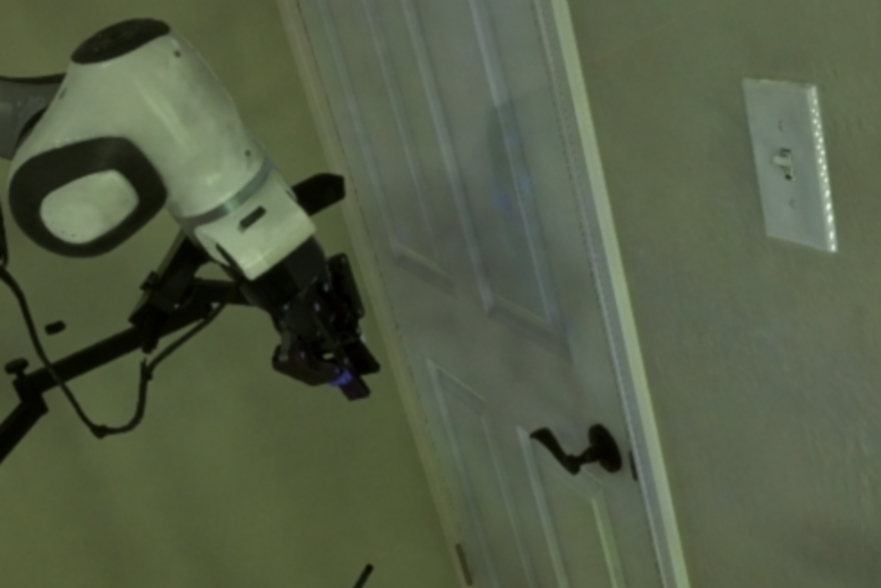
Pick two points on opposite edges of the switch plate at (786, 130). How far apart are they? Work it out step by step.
True size ≈ 12.4 cm
Edge pixels: (778, 81), (800, 243)
Apparent size = √((800 - 778)² + (243 - 81)²) = 163 px
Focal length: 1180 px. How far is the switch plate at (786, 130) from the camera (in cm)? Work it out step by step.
Distance = focal length × true size / apparent size = 1180 × 12.4 / 163 = 89.8 cm
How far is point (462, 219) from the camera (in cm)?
157.3
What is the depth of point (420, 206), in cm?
170.1
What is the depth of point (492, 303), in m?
1.619
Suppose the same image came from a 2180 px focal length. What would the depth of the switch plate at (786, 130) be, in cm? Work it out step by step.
Distance = focal length × true size / apparent size = 2180 × 12.4 / 163 = 165.8 cm
